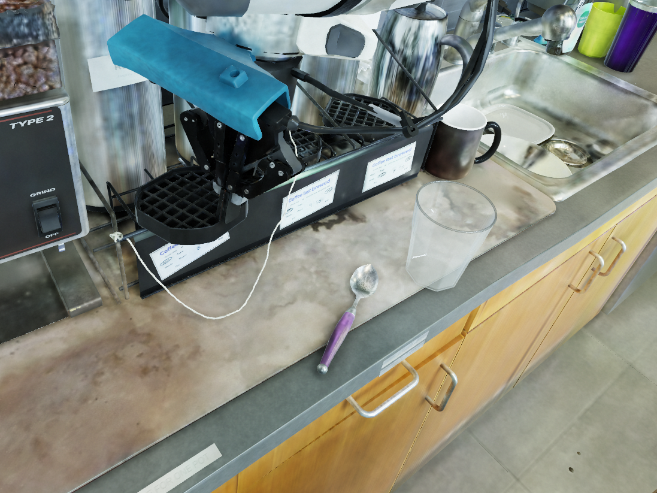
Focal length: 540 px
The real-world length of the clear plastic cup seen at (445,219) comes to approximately 13.6 centimeters.
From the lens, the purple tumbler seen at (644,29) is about 120.3 centimeters away.
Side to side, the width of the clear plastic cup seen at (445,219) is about 8.2 centimeters.
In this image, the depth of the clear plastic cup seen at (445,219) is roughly 69.1 centimeters.
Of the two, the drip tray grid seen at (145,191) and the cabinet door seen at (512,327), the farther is the cabinet door.
